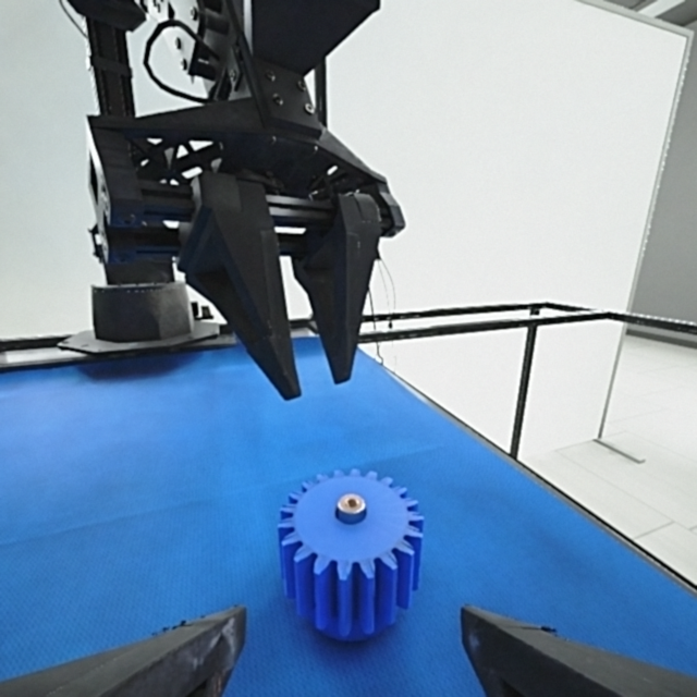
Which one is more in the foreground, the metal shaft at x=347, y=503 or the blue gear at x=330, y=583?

blue gear

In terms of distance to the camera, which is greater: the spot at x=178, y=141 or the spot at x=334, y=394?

spot at x=334, y=394

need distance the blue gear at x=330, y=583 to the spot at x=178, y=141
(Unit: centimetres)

18.5

